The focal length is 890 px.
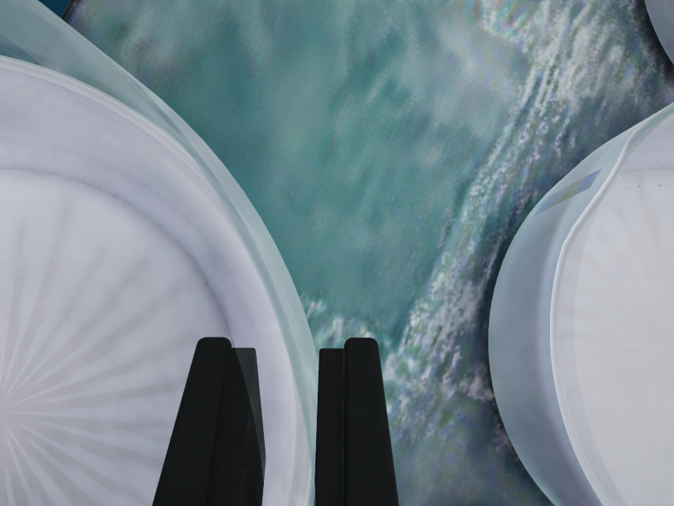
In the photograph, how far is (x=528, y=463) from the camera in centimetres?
29.7

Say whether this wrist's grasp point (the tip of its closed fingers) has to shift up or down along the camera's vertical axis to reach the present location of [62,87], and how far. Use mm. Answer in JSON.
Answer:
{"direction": "up", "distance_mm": 55}

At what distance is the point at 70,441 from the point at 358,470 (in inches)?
7.01

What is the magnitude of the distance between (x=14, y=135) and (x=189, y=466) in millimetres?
173

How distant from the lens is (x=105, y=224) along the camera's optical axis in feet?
0.847

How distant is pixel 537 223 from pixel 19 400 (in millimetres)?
166

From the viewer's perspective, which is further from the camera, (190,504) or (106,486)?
(106,486)

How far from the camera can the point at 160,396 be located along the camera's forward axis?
25.6 centimetres

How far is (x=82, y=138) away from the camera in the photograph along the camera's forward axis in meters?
0.233

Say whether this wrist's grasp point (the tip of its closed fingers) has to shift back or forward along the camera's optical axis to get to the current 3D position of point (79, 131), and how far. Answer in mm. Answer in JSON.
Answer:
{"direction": "forward", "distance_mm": 111}

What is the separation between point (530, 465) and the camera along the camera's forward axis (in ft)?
0.966

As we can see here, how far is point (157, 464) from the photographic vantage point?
0.255 m

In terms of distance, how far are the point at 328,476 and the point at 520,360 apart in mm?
187

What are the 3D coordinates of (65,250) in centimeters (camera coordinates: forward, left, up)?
(25.6, 7.8, 0.1)

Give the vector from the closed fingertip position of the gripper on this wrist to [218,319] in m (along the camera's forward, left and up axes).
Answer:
(0.144, 0.029, 0.001)

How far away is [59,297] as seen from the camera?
0.255 metres

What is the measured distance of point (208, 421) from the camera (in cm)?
10.0

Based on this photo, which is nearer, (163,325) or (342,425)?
(342,425)

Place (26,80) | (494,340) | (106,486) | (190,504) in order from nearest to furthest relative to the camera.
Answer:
(190,504)
(26,80)
(106,486)
(494,340)

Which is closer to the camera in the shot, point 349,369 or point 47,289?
point 349,369

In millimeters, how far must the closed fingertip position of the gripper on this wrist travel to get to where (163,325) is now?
148

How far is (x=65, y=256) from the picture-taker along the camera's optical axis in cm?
25.6

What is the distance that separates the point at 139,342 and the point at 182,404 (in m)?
0.160

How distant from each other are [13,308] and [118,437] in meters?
0.047

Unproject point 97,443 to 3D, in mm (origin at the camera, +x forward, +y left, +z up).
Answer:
(253, 68, -54)

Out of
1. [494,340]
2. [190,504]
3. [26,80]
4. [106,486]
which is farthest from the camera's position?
[494,340]

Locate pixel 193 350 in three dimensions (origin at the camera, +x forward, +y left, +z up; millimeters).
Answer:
(259, 42, -28)
